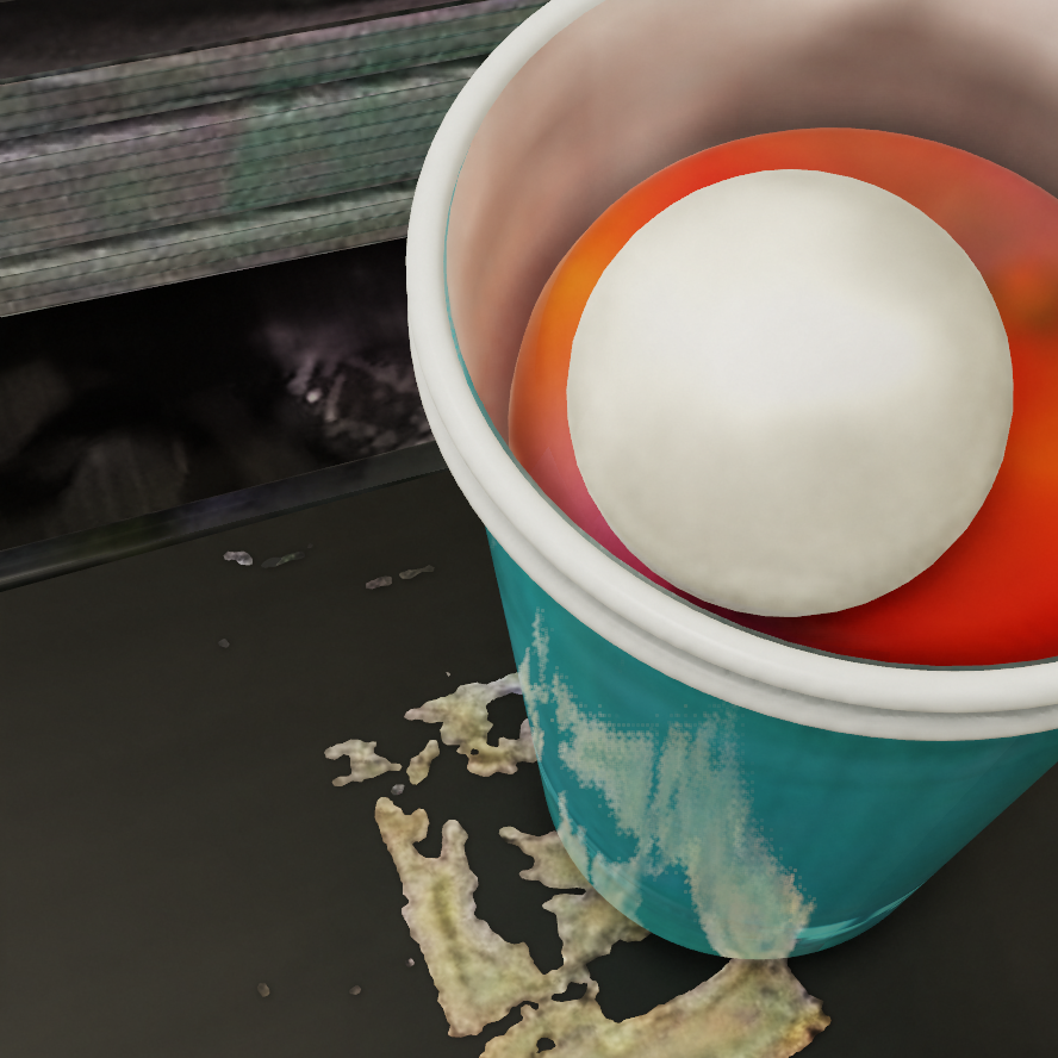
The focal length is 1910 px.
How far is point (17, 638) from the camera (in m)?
0.297
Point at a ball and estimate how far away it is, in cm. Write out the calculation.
Location: (801, 437)
Endpoints: (745, 612), (833, 174)
Size in the image = sqrt((833 - 745)**2 + (612 - 174)**2) = 447 px
Real size ~ 3.8 cm
Depth = focal length * real size / size in the image = 1910 * 3.8 / 447 = 16.2 cm
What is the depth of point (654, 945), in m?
0.279
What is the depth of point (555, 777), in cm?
24.8
